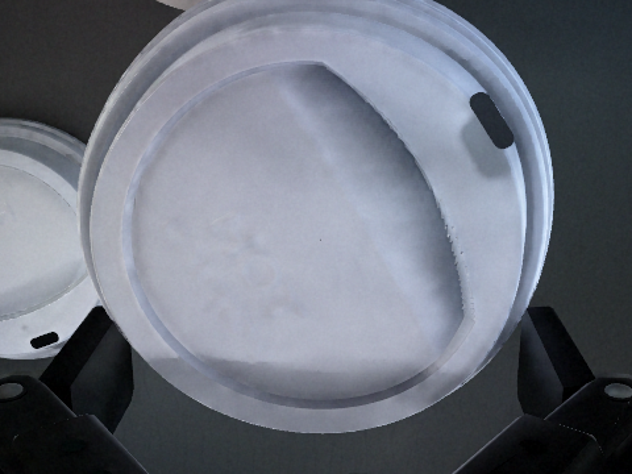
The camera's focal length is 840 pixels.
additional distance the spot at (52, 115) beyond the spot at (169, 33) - 15 centimetres.
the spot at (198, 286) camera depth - 15 centimetres.
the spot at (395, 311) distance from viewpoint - 15 centimetres.
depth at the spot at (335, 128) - 15 centimetres.
